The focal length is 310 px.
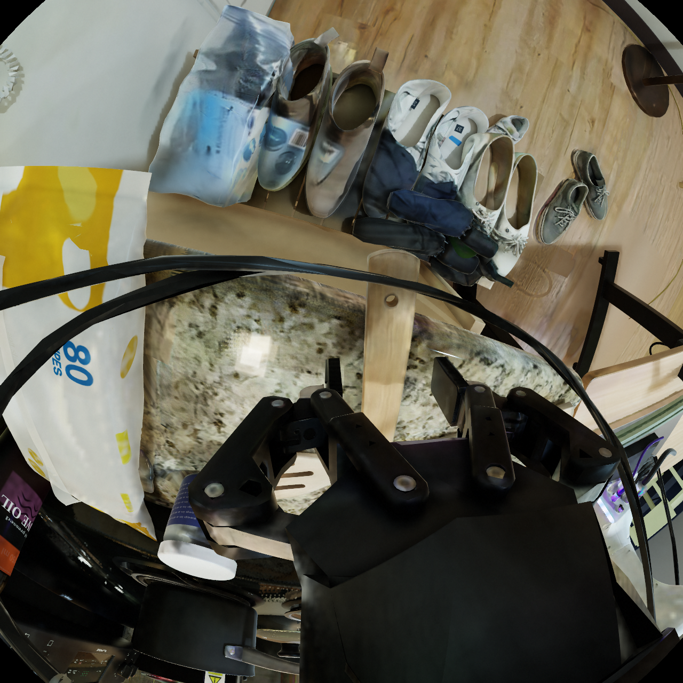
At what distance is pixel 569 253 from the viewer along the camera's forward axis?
0.998 meters

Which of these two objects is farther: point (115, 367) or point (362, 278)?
point (115, 367)

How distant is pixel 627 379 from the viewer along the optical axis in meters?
0.346

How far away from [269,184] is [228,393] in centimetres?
35.1

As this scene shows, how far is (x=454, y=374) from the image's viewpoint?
0.142m

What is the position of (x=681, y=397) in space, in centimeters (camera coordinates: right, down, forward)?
(71.5, 11.8, 36.4)

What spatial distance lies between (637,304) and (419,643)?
1.371 m

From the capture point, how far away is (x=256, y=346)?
6.87 inches

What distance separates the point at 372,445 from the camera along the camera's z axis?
0.084 metres

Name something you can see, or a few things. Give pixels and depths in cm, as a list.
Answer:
- pale shoe [489, 143]: 39.6 cm
- dark saucepan [168, 625]: 22.1 cm
- clear plastic bag [225, 171]: 32.5 cm
- boot [293, 111]: 31.2 cm

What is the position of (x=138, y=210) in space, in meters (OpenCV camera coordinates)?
(-0.087, -0.056, 0.106)

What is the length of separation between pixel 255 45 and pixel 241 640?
0.735 m

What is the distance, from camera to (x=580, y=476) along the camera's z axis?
7.3 cm

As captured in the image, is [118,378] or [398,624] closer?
[398,624]

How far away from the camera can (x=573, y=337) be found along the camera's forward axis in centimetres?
121.1

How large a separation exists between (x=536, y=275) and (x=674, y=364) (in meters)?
0.782

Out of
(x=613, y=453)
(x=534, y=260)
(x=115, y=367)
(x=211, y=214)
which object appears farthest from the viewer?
(x=534, y=260)

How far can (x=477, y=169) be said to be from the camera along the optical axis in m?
0.420
